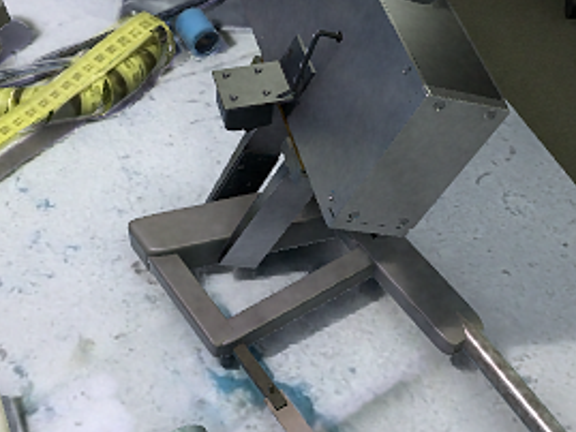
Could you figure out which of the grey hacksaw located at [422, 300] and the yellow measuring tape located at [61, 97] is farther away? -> the yellow measuring tape
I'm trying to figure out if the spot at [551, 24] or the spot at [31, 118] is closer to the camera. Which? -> the spot at [31, 118]
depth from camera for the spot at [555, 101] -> 1769 millimeters
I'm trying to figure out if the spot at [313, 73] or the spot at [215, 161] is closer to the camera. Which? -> the spot at [313, 73]
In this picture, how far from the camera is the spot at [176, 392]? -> 557 millimeters
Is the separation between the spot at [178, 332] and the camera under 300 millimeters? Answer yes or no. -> no
